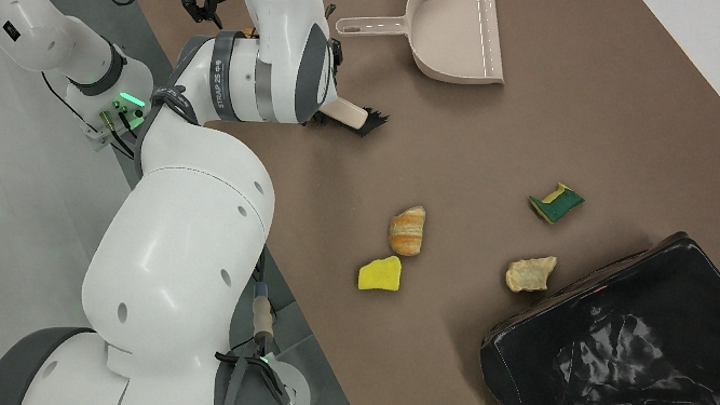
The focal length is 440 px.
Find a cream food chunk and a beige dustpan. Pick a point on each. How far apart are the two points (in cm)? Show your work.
Cream food chunk: at (534, 272), depth ≈ 72.8 cm
Beige dustpan: at (446, 52), depth ≈ 81.6 cm
Gap across the image ≈ 42.2 cm
Depth gap = 81.6 − 72.8 = 8.8 cm
Straight-line distance = √(gap across the image² + depth gap²) = √(42.2² + 8.8²) = 43.1 cm
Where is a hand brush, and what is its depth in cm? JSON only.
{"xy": [333, 109], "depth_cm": 79.8}
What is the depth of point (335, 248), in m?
0.83
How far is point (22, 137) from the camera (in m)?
1.31
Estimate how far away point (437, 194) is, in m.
0.80
